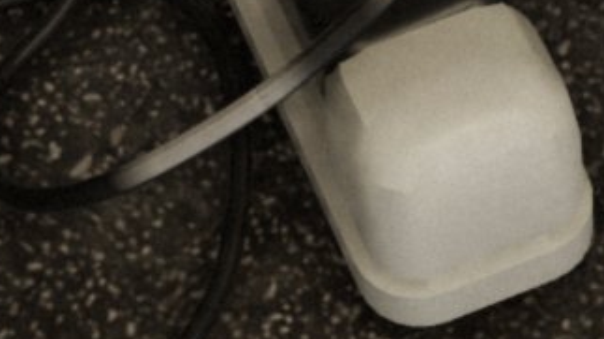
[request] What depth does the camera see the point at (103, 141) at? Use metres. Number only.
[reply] 0.519
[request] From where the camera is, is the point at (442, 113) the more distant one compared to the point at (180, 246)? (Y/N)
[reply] N.
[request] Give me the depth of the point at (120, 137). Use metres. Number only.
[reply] 0.519
